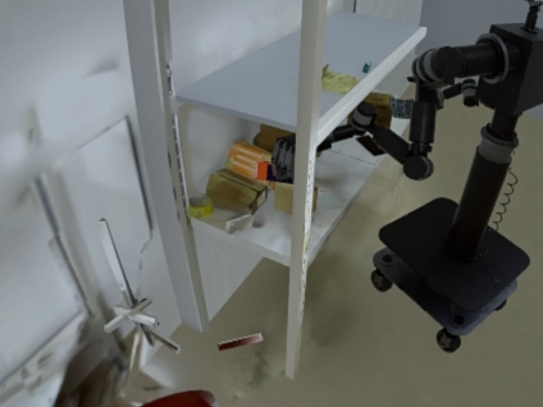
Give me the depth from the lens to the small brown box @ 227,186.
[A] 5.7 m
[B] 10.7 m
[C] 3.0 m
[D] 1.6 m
D
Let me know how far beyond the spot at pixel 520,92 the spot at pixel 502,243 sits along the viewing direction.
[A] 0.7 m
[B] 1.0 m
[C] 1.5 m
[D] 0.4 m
A
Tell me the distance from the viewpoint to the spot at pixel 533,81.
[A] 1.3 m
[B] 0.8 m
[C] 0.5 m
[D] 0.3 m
A
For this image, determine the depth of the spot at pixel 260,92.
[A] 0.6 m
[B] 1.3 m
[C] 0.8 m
B
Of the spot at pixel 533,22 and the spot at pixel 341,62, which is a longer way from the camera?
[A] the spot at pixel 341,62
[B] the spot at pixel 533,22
A
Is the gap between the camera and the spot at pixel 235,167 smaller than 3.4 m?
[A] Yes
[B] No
A
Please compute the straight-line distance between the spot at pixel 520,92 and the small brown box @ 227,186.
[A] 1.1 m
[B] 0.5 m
A
